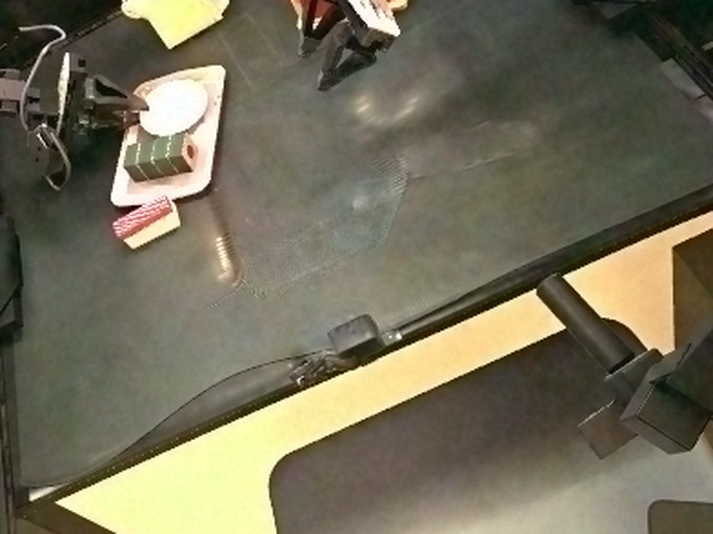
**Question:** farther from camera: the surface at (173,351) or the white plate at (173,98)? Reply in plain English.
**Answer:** The white plate at (173,98).

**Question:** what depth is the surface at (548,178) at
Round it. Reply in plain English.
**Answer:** 35 in.

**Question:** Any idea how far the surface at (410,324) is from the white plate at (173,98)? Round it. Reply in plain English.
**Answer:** Approximately 20 in.

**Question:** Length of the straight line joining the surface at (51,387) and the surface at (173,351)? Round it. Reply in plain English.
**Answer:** The distance is about 6 in.

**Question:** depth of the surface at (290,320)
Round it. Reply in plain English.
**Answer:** It's about 36 in away.

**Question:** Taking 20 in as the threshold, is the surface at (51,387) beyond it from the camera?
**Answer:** Yep.

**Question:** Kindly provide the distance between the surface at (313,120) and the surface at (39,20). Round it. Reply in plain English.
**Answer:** About 21 in.

